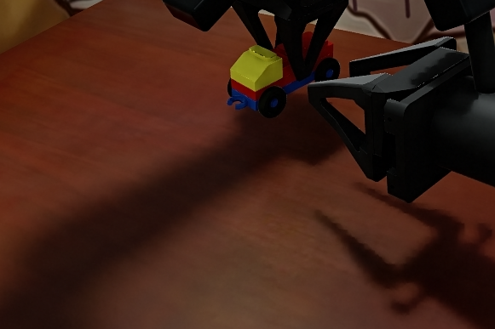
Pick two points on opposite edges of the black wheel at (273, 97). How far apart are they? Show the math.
Actual size ≈ 2.8 cm
Edges: (264, 117), (280, 86)
Apparent size = √((280 − 264)² + (117 − 86)²) = 35 px
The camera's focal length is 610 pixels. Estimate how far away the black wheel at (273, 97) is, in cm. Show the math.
Depth = focal length × actual size ÷ apparent size = 610 × 2.8 ÷ 35 = 48.8 cm
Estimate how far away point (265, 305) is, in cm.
40.5
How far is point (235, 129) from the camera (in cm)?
57.8
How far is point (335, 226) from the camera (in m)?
0.463
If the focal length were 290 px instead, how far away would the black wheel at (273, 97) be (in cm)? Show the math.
Depth = focal length × actual size ÷ apparent size = 290 × 2.8 ÷ 35 = 23.2 cm
